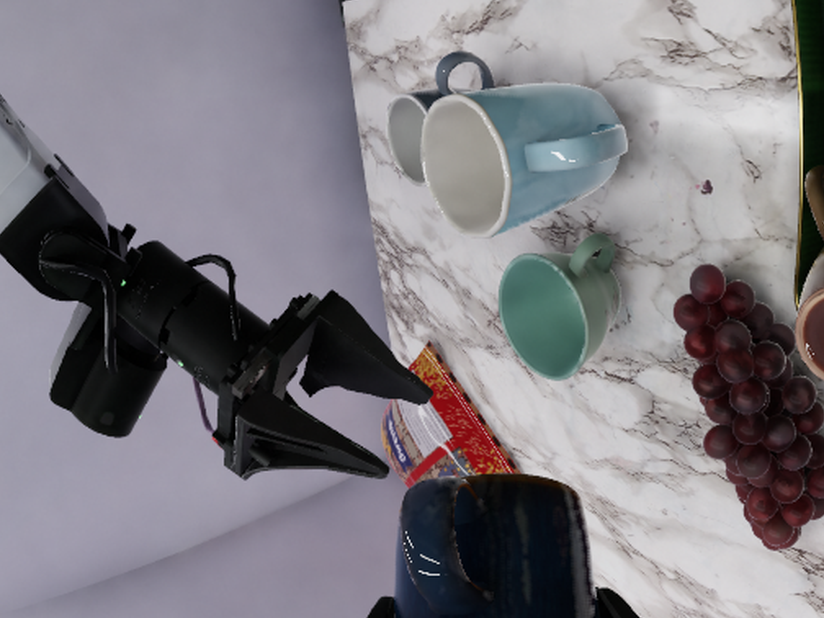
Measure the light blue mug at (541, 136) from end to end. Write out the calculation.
Physical size ≈ 12.4 cm
Edges: (426, 183), (612, 109)
Size in the image = √((612 - 426)² + (183 - 109)²) = 200 px
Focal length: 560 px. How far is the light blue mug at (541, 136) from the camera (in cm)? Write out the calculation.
Distance from the camera = focal length · physical size / size in the image = 560 · 12.4 / 200 = 34.7 cm
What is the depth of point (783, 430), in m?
0.257
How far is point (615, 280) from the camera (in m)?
0.373
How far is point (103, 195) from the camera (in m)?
0.560
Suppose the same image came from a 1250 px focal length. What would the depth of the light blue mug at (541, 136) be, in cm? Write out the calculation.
Distance from the camera = focal length · physical size / size in the image = 1250 · 12.4 / 200 = 77.5 cm
